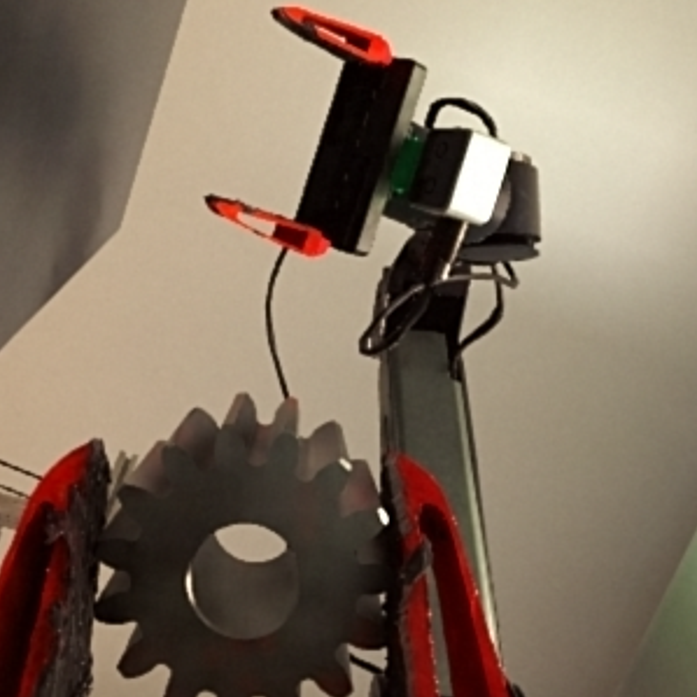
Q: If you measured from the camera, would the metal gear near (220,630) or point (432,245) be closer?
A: The metal gear near (220,630)
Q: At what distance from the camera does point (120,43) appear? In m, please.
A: 0.72 m
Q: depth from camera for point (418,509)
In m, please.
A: 0.11 m
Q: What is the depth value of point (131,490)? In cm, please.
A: 10 cm
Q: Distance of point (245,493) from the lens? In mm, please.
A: 105 mm
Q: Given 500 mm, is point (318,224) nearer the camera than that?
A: Yes
